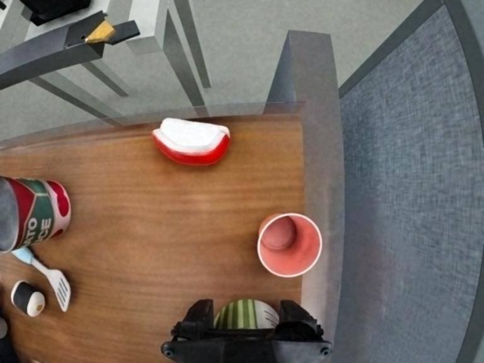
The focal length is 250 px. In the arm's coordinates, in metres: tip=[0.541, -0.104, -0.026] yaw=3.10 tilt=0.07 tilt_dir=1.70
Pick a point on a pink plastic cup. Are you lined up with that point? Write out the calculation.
Pink plastic cup: at (279, 233)
Where the gripper would land: (245, 302)
Error right in the picture ~ 0.028 m
Error up in the picture ~ 0.063 m
Picture right, in the arm's axes = (cos(yaw), sin(yaw)) = (cos(3.10), sin(3.10)) = (-0.999, 0.042)
Picture up, in the arm's axes = (-sin(yaw), cos(yaw)) = (-0.042, -0.999)
Move = error right * picture right + error up * picture up = 0.028 * (-0.999, 0.042) + 0.063 * (-0.042, -0.999) = (-0.031, -0.062) m
Goal = tip + move = (0.541, -0.104) + (-0.031, -0.062) = (0.510, -0.166) m
Length of the move = sqrt((-0.031)**2 + (-0.062)**2) = 0.069 m
Lined up (within 0.02 m)? 0.069 >= 0.02, so no
